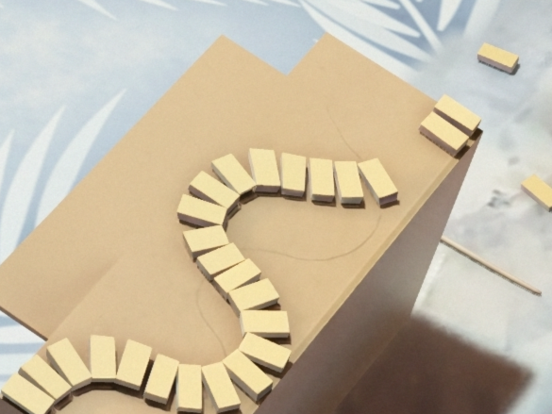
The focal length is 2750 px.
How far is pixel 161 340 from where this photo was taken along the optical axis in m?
1.086

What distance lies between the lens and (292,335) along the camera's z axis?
110.1cm

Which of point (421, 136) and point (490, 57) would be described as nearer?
point (421, 136)

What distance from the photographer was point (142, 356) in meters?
1.073

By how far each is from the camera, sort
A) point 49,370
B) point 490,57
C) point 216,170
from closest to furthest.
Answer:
point 49,370
point 216,170
point 490,57

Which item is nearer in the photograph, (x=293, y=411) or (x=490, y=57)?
(x=293, y=411)

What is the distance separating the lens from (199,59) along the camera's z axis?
1177mm

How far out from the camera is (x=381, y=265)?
114.8 cm

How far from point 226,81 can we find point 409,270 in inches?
4.82

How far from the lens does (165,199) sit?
3.702 feet

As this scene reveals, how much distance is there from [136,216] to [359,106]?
0.395 ft

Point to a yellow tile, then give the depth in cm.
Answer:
[233, 280], 110.4 cm

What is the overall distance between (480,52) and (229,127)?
0.942 feet

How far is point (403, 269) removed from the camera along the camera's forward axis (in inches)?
47.35

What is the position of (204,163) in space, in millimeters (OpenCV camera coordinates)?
(-30, -18, 1144)

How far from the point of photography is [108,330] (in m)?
1.084

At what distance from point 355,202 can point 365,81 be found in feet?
0.225

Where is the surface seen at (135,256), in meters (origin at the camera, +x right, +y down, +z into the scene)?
(-0.057, 0.020, 1.108)
